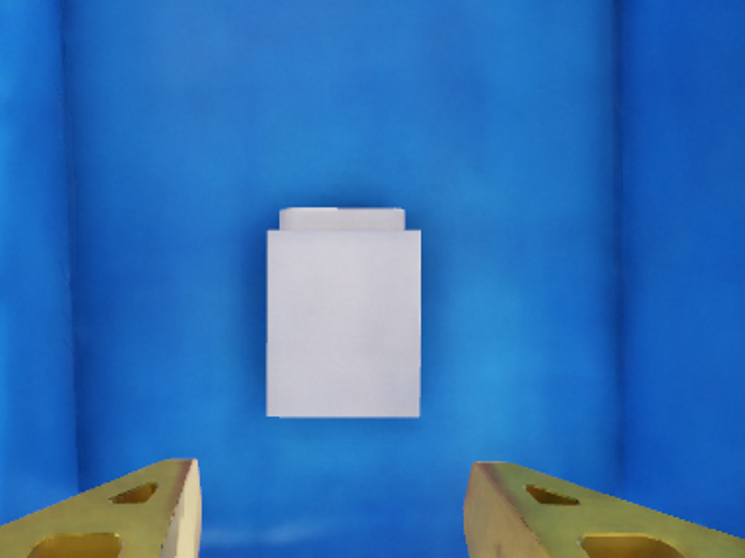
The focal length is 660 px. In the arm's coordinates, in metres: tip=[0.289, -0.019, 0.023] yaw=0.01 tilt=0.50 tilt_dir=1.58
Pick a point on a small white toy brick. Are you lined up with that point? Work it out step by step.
Small white toy brick: at (350, 266)
Spot straight below the gripper: (315, 409)
Gap right in the picture ≈ 0.006 m
Gap up in the picture ≈ 0.033 m
Picture right, in the arm's axes = (cos(yaw), sin(yaw)) = (cos(0.01), sin(0.01)) = (1.000, 0.010)
Picture up, in the arm's axes = (-sin(yaw), cos(yaw)) = (-0.010, 1.000)
Move = gap right · picture right + gap up · picture up = 0.006 · (1.000, 0.010) + 0.033 · (-0.010, 1.000) = (0.006, 0.033) m
Target = tip + move = (0.289, -0.019) + (0.006, 0.033) = (0.295, 0.014) m
Distance to move = √(0.006² + 0.033²) = 0.034 m
Lined up (within 0.02 m)? 0.034 ≥ 0.02, so no
